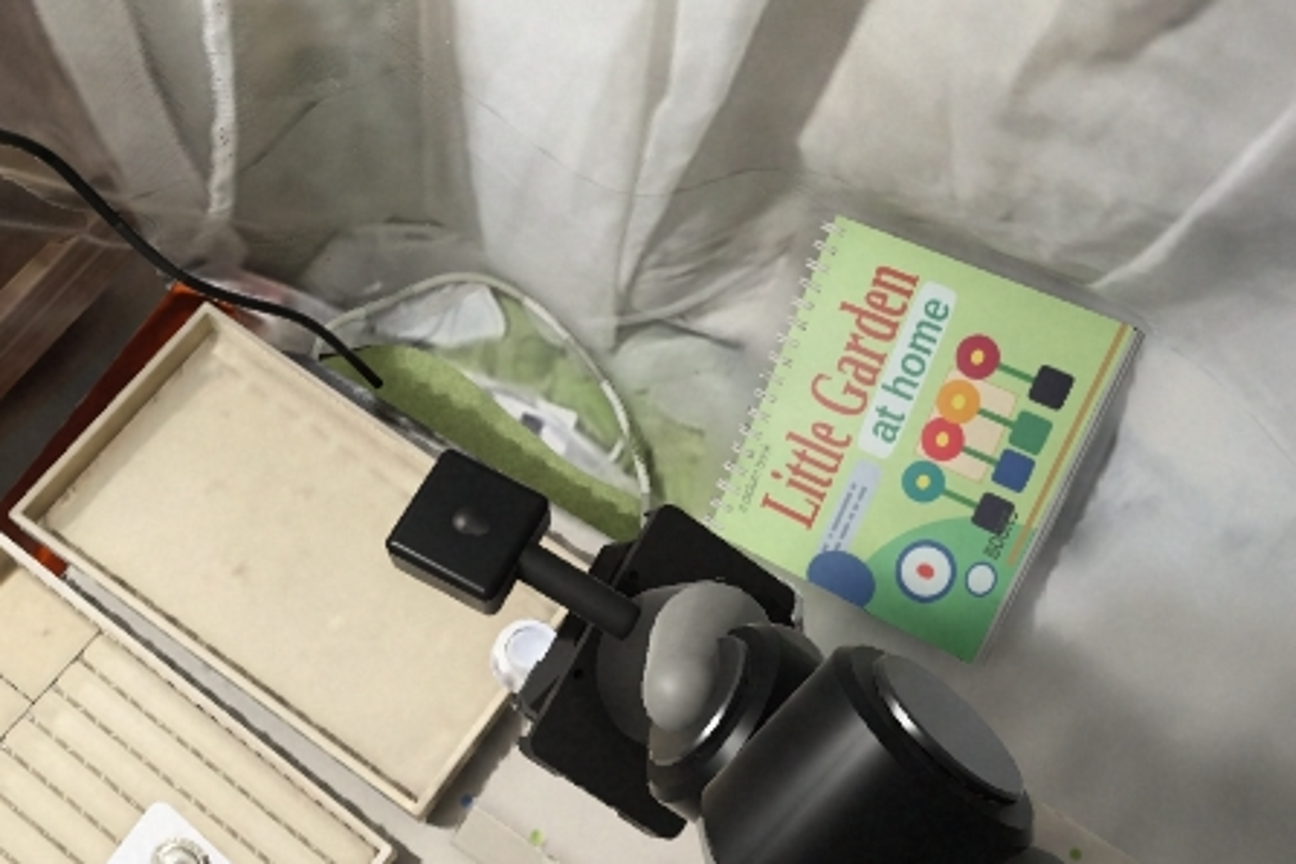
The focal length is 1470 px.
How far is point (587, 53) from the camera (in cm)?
63.8
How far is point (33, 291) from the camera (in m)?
0.698
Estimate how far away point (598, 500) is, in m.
0.823
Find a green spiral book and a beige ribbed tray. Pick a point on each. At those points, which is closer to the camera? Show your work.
Green spiral book: at (926, 459), depth ≈ 73.4 cm
Beige ribbed tray: at (82, 734), depth ≈ 61.5 cm
Depths: 61.5 < 73.4
Closer: beige ribbed tray
